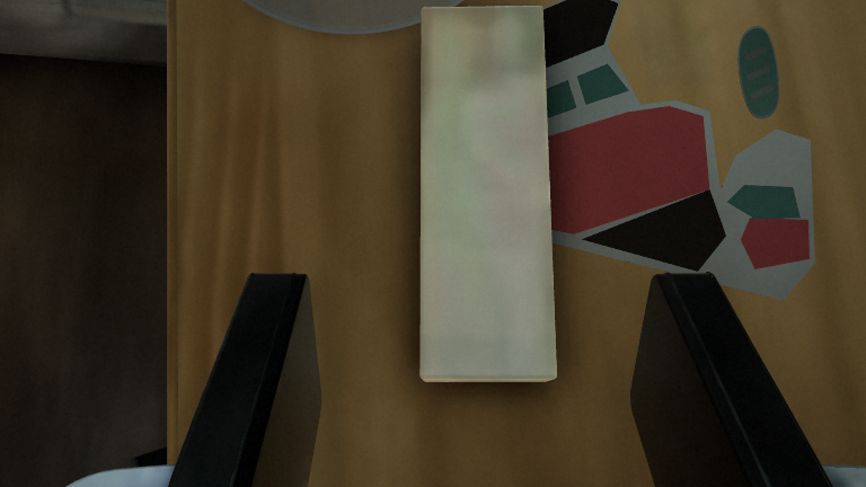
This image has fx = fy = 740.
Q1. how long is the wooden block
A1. I'd put the wooden block at 7.6cm.

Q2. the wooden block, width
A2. Just about 2.5cm.

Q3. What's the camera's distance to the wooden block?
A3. About 14.9cm.

